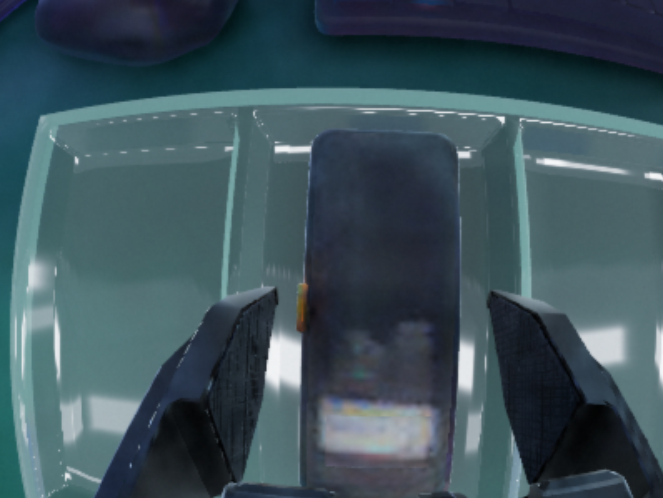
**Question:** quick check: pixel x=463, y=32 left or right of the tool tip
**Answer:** right

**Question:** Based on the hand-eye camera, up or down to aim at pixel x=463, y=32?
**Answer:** up

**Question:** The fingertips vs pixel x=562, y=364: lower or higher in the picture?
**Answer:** higher

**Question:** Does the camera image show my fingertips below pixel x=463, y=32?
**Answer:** yes

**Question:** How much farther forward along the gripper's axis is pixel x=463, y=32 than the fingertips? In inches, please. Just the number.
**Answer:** 2.8

